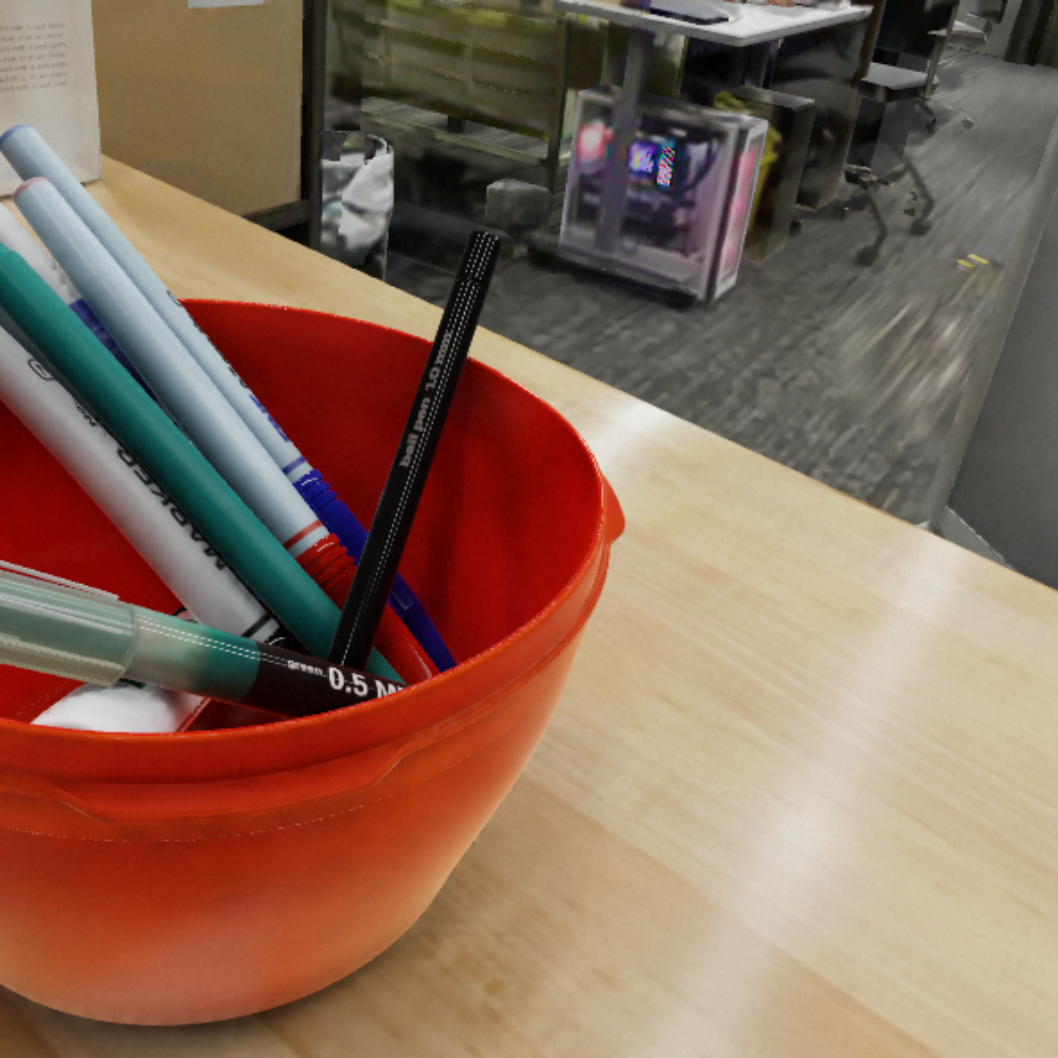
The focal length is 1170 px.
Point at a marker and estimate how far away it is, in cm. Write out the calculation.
Position in the image: (208, 403)
Endpoints: (22, 182), (307, 547)
Size in the image = sqrt((307 - 22)^2 + (547 - 182)^2) = 463 px
Actual size ≈ 8.8 cm
Distance = focal length * actual size / size in the image = 1170 * 8.8 / 463 = 22.2 cm
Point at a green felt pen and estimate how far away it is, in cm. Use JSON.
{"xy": [15, 287], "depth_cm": 21.3}
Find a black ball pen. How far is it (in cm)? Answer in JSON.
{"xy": [414, 455], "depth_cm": 22.6}
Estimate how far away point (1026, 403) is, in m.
1.708
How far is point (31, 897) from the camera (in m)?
0.155
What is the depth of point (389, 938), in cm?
20.6
